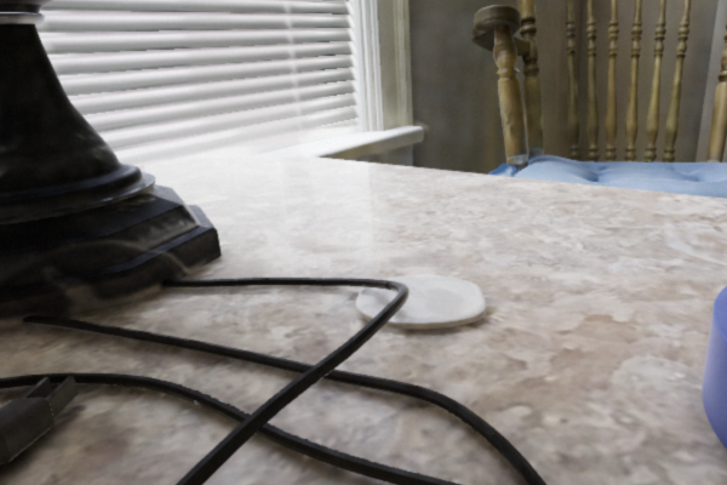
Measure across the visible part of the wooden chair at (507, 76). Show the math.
Actual size ~ 23.7 cm
Endpoints: (502, 4), (514, 165)
Size in the image = sqrt((514 - 502)**2 + (165 - 4)**2) = 161 px
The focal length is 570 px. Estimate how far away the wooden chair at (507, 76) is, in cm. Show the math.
Distance = focal length * actual size / size in the image = 570 * 23.7 / 161 = 83.9 cm
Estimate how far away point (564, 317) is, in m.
0.206
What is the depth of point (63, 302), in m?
0.212
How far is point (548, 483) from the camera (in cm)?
12.9
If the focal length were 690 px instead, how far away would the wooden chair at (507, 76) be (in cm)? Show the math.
Distance = focal length * actual size / size in the image = 690 * 23.7 / 161 = 101.6 cm
